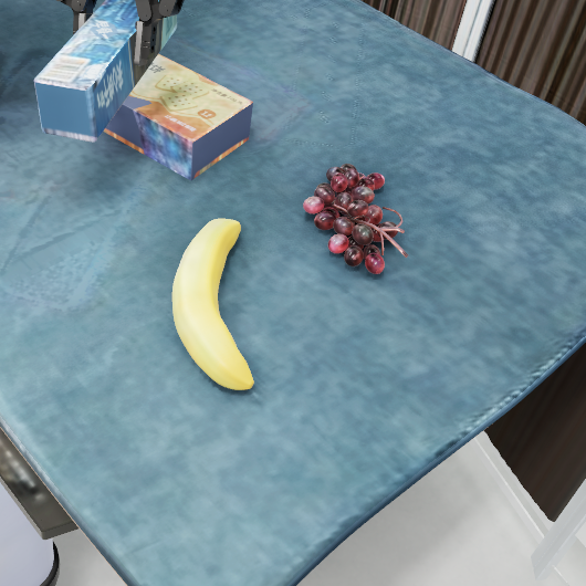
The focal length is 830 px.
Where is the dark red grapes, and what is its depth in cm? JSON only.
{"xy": [337, 176], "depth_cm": 78.2}
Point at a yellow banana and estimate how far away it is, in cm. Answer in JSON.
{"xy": [211, 244], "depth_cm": 70.5}
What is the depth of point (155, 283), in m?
0.713
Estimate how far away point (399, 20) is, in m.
1.282
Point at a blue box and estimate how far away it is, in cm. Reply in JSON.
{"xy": [101, 70], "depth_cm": 65.4}
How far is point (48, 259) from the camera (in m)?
0.722
